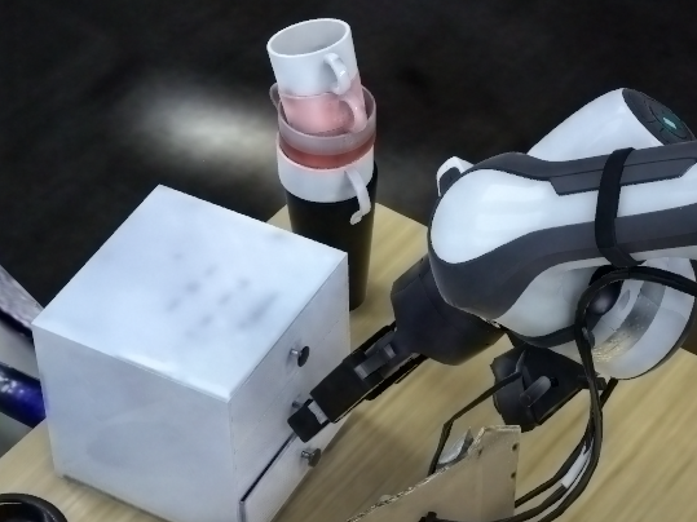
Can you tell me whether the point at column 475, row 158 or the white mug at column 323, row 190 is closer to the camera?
the white mug at column 323, row 190
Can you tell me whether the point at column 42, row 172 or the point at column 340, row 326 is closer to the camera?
the point at column 340, row 326
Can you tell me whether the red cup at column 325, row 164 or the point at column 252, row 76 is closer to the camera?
the red cup at column 325, row 164
